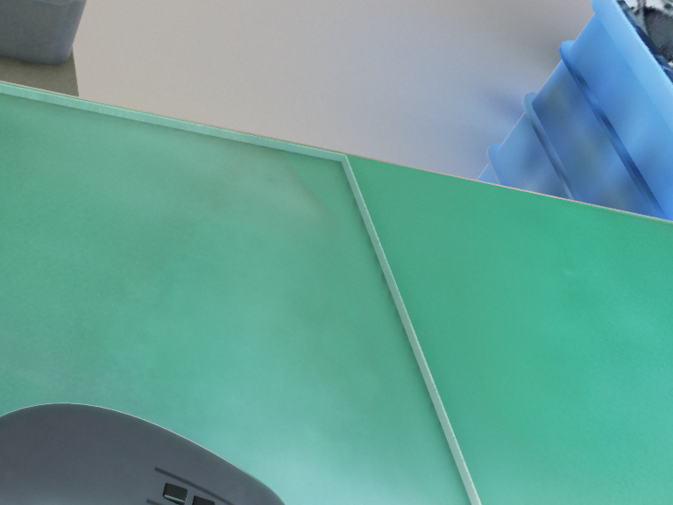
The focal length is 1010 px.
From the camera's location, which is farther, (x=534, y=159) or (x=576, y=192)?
(x=534, y=159)

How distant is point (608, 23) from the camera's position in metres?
1.089

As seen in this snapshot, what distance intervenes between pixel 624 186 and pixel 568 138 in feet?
0.379

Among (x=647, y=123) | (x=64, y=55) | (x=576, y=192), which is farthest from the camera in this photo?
(x=64, y=55)

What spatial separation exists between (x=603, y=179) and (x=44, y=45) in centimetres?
77.9

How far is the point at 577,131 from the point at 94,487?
915 mm

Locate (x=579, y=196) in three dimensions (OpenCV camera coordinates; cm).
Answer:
(26.7, -6.1, 111.1)

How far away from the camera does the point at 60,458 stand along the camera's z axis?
308 mm

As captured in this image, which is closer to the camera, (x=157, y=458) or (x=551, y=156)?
(x=157, y=458)

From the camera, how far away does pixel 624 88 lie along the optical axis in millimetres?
1071

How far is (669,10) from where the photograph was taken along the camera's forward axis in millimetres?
1160

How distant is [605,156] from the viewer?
3.555 feet

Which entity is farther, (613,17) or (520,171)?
(520,171)

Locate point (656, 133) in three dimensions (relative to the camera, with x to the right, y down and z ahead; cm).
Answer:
(32.3, -12.0, 102.0)

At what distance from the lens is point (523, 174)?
1.207m

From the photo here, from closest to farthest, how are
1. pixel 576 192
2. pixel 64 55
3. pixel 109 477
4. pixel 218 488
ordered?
1. pixel 109 477
2. pixel 218 488
3. pixel 576 192
4. pixel 64 55

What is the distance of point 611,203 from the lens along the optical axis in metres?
1.065

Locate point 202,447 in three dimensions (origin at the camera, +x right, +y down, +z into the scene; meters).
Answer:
(-0.045, 0.066, 0.345)

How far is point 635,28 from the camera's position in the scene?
1064 mm

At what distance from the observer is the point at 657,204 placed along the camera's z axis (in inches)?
39.42

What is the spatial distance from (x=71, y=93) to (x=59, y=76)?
0.115 feet

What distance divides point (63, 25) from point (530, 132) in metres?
0.647

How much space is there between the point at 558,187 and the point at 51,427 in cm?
90.6
